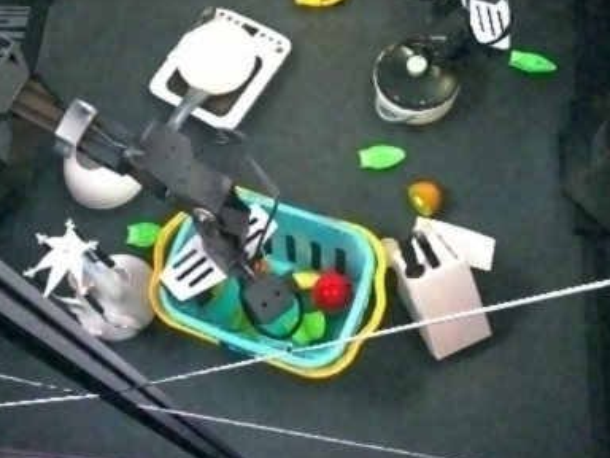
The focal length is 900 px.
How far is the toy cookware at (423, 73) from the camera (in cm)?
118.3
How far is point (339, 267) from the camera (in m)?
1.20
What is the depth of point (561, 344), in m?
1.10
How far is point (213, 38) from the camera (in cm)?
135.5
